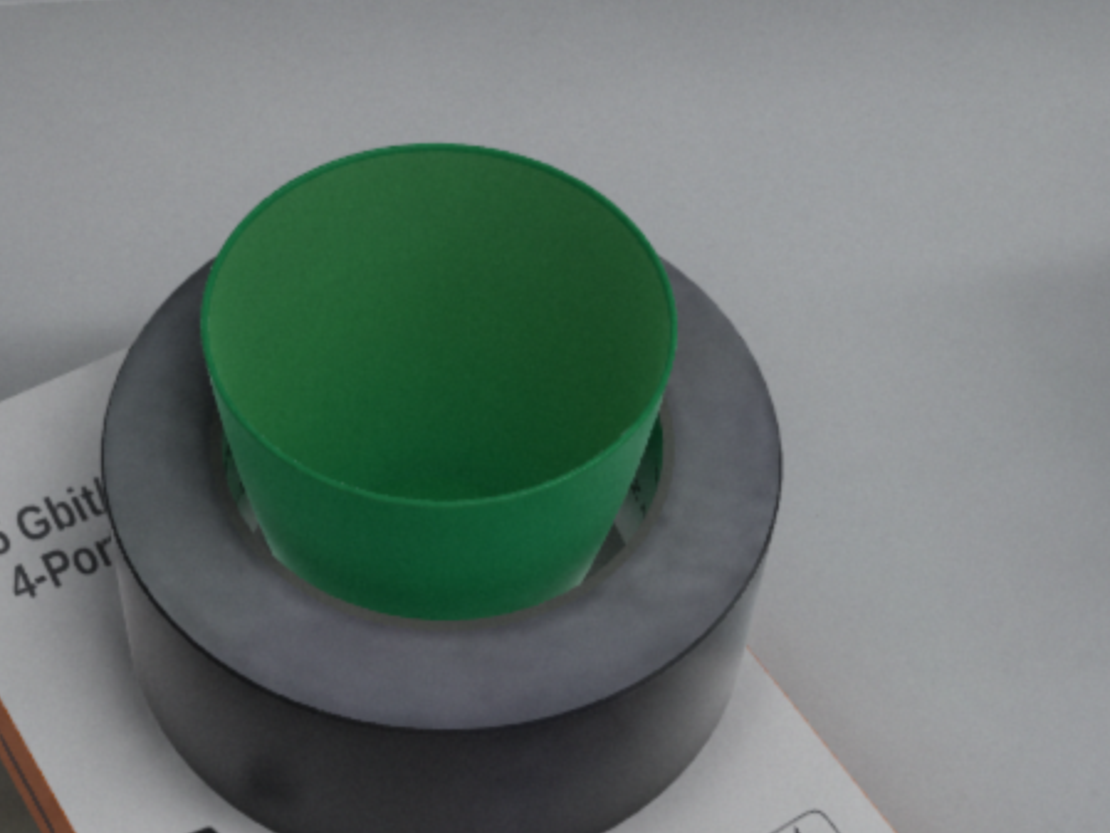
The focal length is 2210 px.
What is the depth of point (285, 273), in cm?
38.6
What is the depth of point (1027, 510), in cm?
48.8
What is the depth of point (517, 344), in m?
0.409
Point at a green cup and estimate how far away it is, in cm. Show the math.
Pixel: (389, 302)
Edges: (202, 301), (644, 448)
Size in pixels = sqrt((644 - 202)^2 + (448 - 301)^2) = 466 px
Actual size ≈ 7.7 cm
Distance from the camera = focal length * actual size / size in pixels = 2210 * 7.7 / 466 = 36.5 cm
